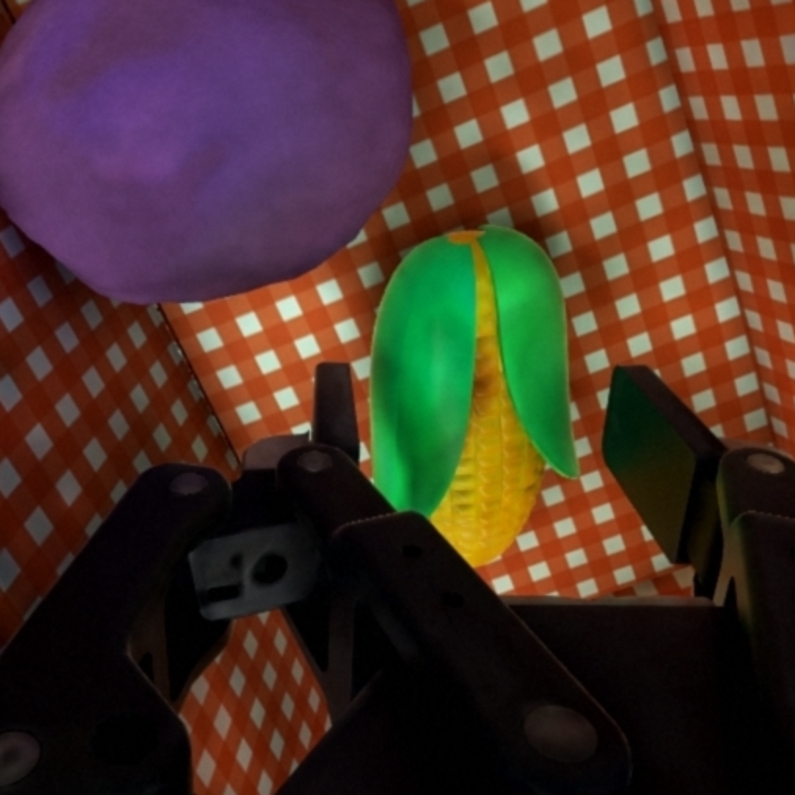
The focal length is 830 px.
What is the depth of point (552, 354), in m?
0.17
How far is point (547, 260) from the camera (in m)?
0.17
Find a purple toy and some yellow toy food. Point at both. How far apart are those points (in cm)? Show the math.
Purple toy: pixel (264, 82), depth ≈ 12.6 cm
Yellow toy food: pixel (476, 426), depth ≈ 17.0 cm
Offset across the image ≈ 7.0 cm
Depth offset = 17.0 − 12.6 = 4.4 cm
Distance = √(offset across the image² + depth offset²) = √(7.0² + 4.4²) = 8.3 cm
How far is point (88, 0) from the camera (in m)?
0.13
